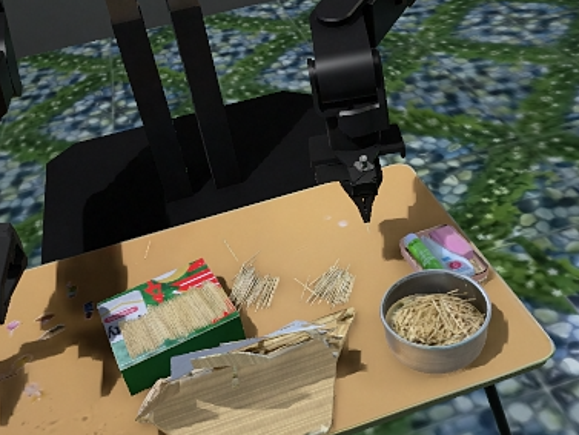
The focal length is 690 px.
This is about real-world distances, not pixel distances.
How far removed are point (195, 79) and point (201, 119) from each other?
3.02 inches

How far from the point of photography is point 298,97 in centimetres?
158.1

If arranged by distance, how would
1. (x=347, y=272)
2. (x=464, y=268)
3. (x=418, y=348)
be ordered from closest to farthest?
(x=418, y=348) → (x=464, y=268) → (x=347, y=272)

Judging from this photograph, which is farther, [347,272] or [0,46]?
[0,46]

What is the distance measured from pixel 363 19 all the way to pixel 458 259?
0.30 meters

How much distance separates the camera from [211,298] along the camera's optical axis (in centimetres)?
79.8

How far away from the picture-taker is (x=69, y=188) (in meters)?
1.41

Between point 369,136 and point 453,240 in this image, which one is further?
point 453,240

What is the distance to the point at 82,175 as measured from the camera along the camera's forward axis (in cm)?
144.3

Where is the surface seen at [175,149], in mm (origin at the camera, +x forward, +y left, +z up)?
(1257, 204, 122)

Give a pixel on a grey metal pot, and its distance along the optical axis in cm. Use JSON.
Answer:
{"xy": [443, 278], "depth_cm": 77.1}

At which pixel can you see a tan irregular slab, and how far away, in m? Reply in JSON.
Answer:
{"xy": [303, 361], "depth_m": 0.750}

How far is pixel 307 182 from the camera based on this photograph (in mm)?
1296

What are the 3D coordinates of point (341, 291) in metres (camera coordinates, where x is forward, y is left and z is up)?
(0.831, -0.063, -0.088)

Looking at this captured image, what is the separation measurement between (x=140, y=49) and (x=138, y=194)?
316 mm

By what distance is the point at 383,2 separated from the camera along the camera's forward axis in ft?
2.44

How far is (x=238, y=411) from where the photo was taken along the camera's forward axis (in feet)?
2.34

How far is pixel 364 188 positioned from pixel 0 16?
1.994 feet

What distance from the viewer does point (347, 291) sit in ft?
2.73
